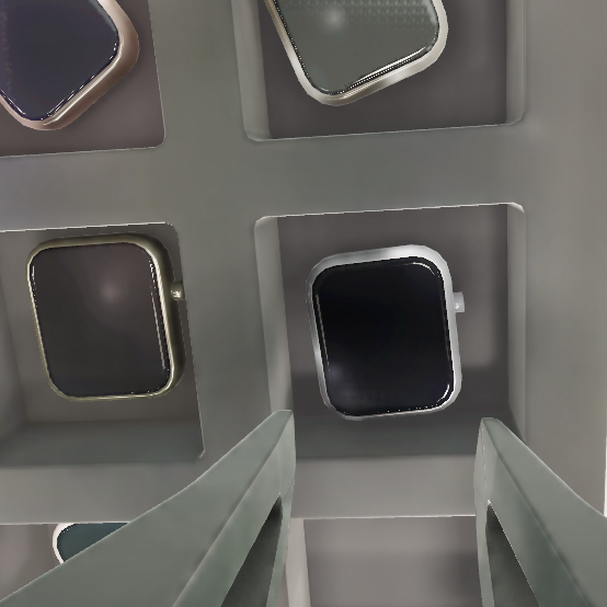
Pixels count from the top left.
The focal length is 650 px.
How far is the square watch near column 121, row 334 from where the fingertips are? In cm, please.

8.6 centimeters.

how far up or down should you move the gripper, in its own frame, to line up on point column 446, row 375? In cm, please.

1.8 centimeters down.

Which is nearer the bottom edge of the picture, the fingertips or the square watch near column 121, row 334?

The fingertips.

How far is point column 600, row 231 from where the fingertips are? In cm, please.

6.6 centimeters.

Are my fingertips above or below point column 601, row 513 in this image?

Above.

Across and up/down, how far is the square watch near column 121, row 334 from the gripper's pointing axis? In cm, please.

6.9 centimeters to the left, 1.0 centimeters down.

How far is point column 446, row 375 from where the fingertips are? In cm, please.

5.2 centimeters.

